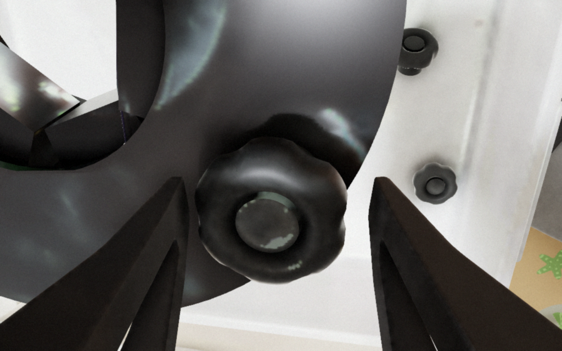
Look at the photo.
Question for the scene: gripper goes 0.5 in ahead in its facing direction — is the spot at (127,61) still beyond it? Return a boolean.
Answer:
True
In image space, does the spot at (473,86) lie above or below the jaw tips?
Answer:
Above.
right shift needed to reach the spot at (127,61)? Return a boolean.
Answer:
False
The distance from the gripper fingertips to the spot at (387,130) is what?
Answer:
12.0 in.
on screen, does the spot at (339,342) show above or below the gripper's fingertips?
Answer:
Below.
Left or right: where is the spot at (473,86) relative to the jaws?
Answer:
Right.
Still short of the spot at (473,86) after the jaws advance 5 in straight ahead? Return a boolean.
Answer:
True
